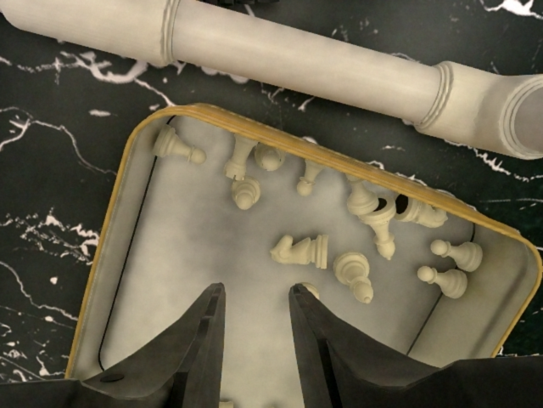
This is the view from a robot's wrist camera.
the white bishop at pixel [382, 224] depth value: 19.3 centimeters
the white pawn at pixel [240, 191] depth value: 18.4 centimeters
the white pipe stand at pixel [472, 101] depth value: 16.3 centimeters
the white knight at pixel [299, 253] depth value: 20.1 centimeters
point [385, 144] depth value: 20.2 centimeters
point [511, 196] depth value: 21.3 centimeters
